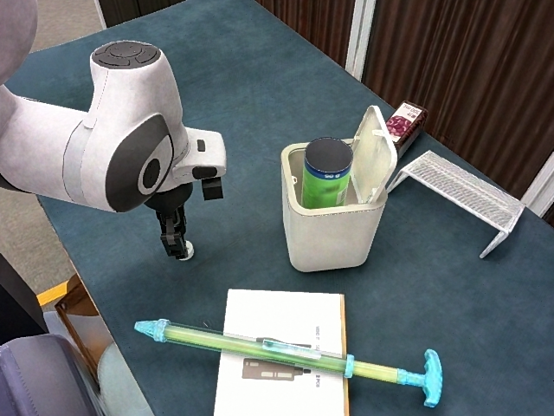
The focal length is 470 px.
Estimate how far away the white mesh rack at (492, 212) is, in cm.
76.6
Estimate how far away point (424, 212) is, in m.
0.840
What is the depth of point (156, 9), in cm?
180.2
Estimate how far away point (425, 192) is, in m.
0.868
